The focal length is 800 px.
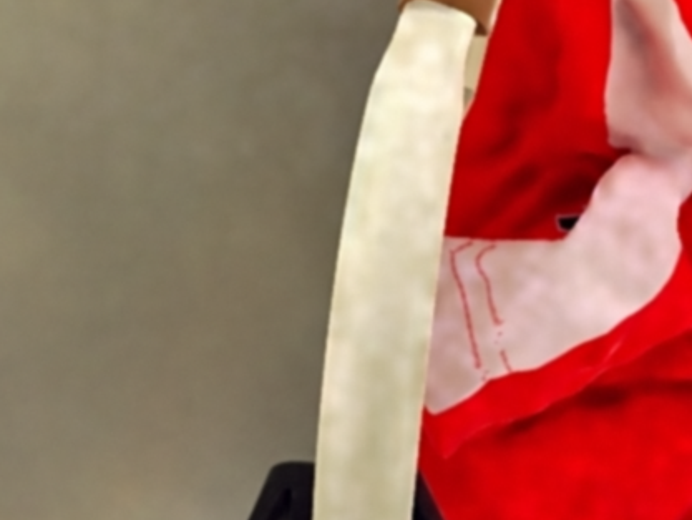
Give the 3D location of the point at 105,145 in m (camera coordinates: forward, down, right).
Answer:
(0.257, -0.040, -0.079)

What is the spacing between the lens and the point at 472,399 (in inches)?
5.55

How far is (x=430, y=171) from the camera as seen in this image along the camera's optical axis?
75mm

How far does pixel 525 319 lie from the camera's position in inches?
5.24

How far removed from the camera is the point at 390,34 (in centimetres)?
25.5

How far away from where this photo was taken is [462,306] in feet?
0.45

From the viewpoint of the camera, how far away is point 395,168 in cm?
7.5

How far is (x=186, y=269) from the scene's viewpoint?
26.2cm

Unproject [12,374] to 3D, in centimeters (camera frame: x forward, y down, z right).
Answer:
(26.4, 3.9, -11.9)

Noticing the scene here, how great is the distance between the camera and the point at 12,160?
10.08 inches

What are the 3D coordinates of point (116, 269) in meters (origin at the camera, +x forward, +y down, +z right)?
(0.261, 0.002, -0.077)

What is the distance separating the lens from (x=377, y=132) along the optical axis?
77 millimetres
